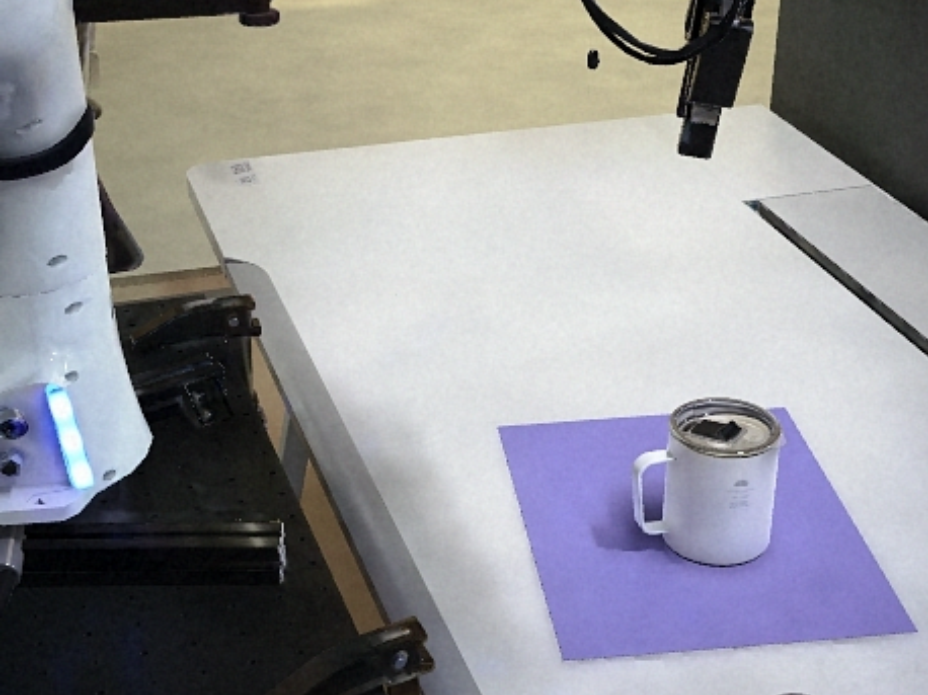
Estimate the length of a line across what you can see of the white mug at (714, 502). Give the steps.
Real size ≈ 10.9 cm
Opposite edges: (632, 487), (771, 513)
Apparent size = √((771 - 632)² + (513 - 487)²) = 141 px
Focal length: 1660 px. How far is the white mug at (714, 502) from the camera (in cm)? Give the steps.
Distance = focal length · real size / apparent size = 1660 · 10.9 / 141 = 128.3 cm
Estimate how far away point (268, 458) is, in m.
1.217
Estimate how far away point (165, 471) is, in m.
1.200
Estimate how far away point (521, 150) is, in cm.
205.4
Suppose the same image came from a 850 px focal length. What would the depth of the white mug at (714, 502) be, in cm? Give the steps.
Distance = focal length · real size / apparent size = 850 · 10.9 / 141 = 65.7 cm
